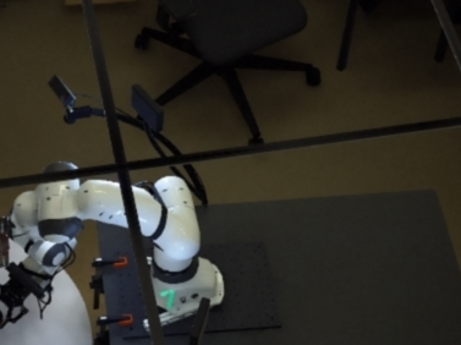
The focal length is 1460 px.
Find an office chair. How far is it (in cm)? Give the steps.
Pixel: (218, 14)
Edge pixels: (159, 24), (308, 20)
Apparent size = sqrt((308 - 159)**2 + (24 - 20)**2) = 149 px
Real size ~ 57.3 cm
Distance = focal length * real size / apparent size = 1460 * 57.3 / 149 = 561.5 cm
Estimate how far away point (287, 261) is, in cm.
437.4
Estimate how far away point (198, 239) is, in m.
3.911
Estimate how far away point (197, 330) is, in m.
3.673
